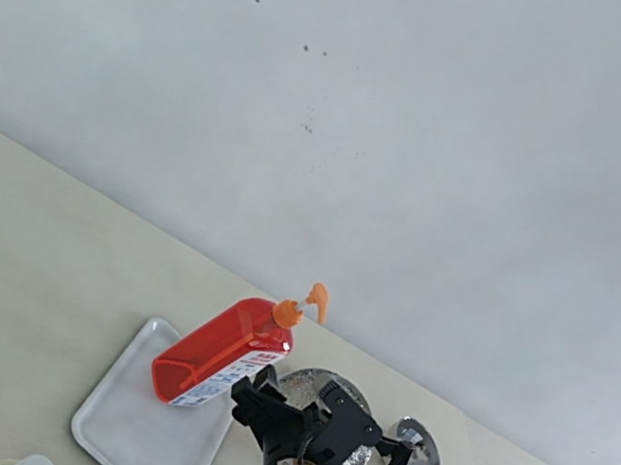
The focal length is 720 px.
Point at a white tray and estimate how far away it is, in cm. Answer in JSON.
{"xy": [121, 430], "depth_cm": 92.3}
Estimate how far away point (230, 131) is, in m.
1.049
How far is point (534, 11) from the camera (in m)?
0.944
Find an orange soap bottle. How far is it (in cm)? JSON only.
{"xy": [204, 359], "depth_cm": 94.3}
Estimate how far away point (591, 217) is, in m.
1.257
